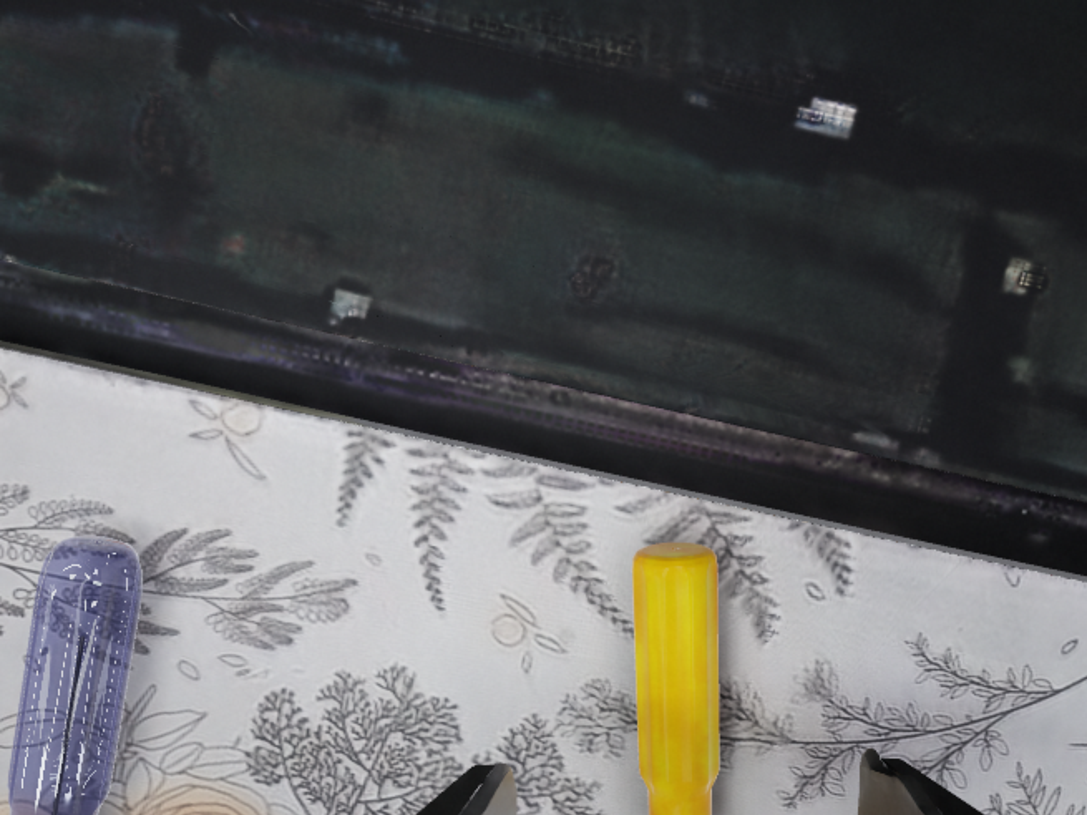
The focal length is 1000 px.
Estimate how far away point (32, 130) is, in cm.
20.5
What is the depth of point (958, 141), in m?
0.207
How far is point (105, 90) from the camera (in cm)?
20.4
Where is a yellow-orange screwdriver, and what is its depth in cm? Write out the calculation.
Pixel: (679, 643)
Edges: (638, 749), (718, 749)
Apparent size = 718 - 638 = 80 px
Physical size ≈ 1.7 cm
Depth = focal length × physical size / apparent size = 1000 × 1.7 / 80 = 21.2 cm
